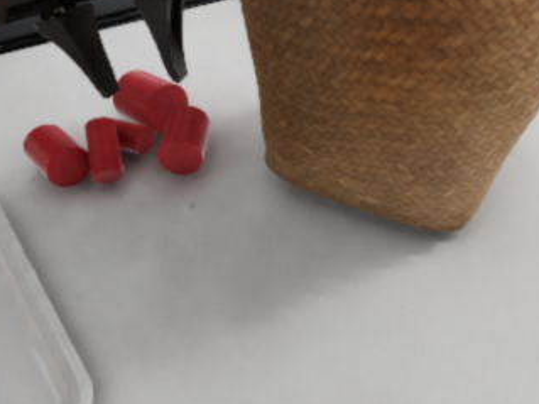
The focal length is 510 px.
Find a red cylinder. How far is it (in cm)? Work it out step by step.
Pixel: (70, 159)
Opposite edges: (32, 130), (82, 180)
Size in the image = sqrt((82 - 32)^2 + (180 - 130)^2) = 71 px
Physical size: about 5.9 cm
Distance = focal length * physical size / size in the image = 510 * 5.9 / 71 = 42.4 cm
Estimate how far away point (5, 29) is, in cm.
71.2
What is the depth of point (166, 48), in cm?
36.5
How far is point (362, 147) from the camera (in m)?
0.302
